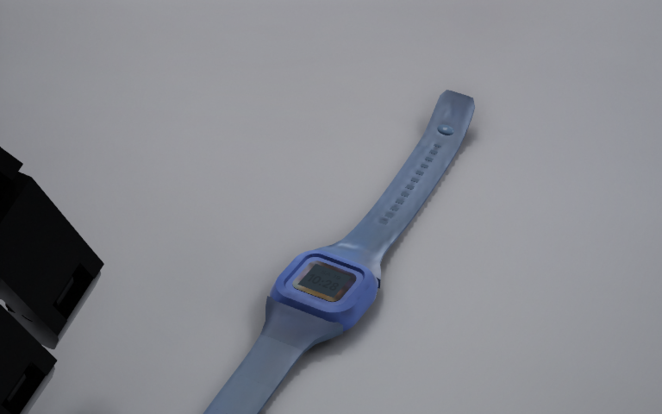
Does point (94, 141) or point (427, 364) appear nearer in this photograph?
point (427, 364)

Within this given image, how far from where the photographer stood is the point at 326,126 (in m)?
0.672

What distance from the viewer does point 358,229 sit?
2.019 feet

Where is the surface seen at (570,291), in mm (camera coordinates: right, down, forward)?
(92, 32, 597)

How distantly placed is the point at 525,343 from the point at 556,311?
0.021 metres

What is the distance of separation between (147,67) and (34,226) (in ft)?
0.800

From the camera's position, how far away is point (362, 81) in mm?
697

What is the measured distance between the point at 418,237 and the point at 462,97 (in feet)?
0.260

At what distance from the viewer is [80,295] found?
19.98 inches

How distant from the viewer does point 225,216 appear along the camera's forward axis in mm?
627

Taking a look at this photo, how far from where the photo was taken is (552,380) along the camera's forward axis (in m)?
0.562

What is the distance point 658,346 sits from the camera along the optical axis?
0.576 m

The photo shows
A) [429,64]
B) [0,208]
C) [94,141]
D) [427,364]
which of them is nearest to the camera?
[0,208]

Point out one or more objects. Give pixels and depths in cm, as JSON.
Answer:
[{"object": "blue watch", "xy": [305, 319], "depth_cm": 57.1}]

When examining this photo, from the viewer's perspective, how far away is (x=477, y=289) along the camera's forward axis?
597 millimetres

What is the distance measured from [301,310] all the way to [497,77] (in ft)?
0.594

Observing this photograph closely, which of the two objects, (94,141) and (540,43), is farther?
(540,43)

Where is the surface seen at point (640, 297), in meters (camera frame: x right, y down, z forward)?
(0.118, 0.035, 0.595)
